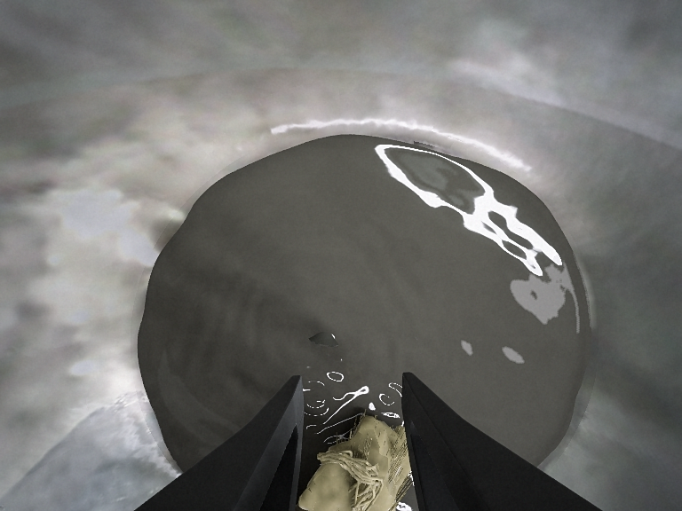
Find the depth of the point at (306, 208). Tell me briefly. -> 14 cm or so.
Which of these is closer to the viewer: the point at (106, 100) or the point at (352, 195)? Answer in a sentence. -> It looks like the point at (106, 100) is nearer.
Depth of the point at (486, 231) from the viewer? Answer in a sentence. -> The depth is 14 cm.
